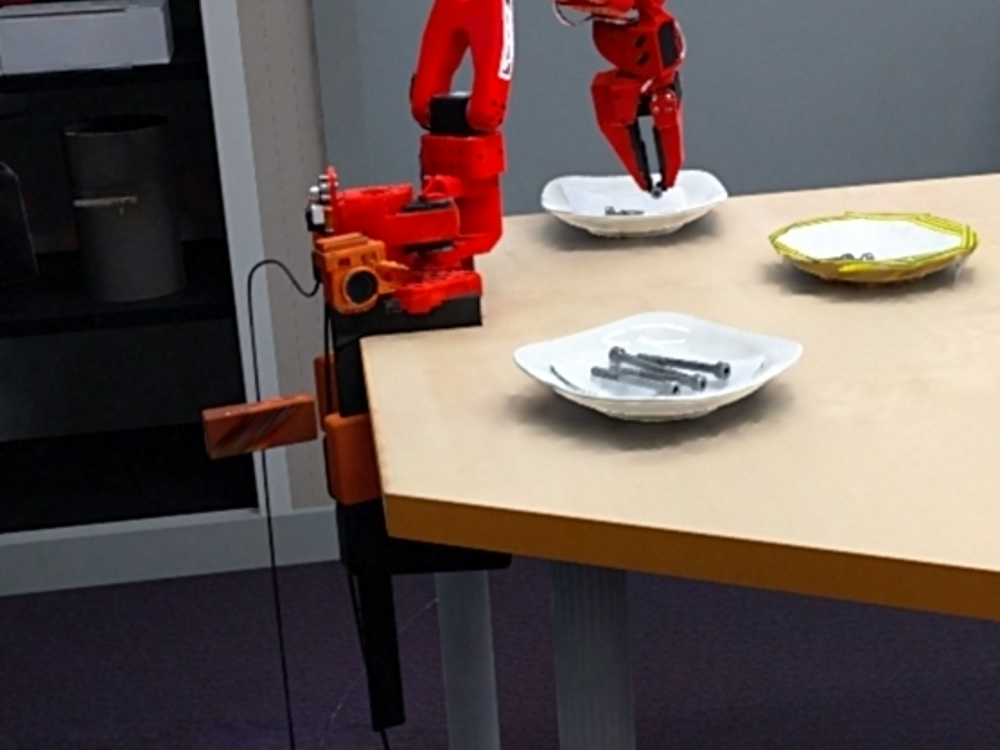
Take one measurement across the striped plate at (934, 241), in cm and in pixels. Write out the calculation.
True size: about 13.7 cm
Opposite edges: (773, 247), (972, 252)
Size in pixels = sqrt((972 - 773)^2 + (252 - 247)^2) = 199 px
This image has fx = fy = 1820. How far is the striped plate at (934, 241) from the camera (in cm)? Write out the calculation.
Distance = focal length * true size / size in pixels = 1820 * 13.7 / 199 = 125.3 cm
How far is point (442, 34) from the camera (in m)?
1.244
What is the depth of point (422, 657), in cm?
236.5
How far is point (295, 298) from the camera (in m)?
2.565
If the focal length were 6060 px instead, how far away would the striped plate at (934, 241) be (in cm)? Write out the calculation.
Distance = focal length * true size / size in pixels = 6060 * 13.7 / 199 = 417.2 cm
